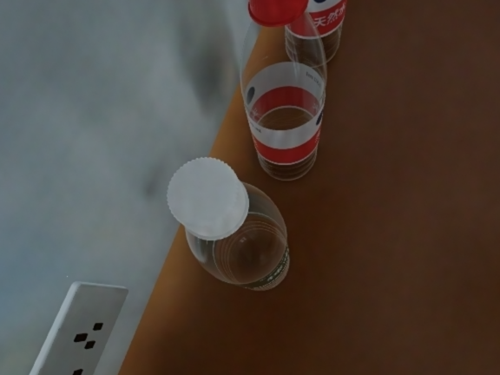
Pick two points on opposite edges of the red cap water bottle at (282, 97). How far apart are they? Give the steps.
Real size ~ 6.1 cm
Edge pixels: (244, 105), (325, 89)
Size in pixels = sqrt((325 - 244)**2 + (105 - 89)**2) = 83 px
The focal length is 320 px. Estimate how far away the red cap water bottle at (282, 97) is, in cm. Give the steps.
Distance from the camera = focal length * real size / size in pixels = 320 * 6.1 / 83 = 23.5 cm
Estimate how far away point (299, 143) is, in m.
0.27
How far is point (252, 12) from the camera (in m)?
0.18
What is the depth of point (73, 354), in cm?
24.3
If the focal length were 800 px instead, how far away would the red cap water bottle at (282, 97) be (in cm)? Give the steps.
Distance from the camera = focal length * real size / size in pixels = 800 * 6.1 / 83 = 58.8 cm
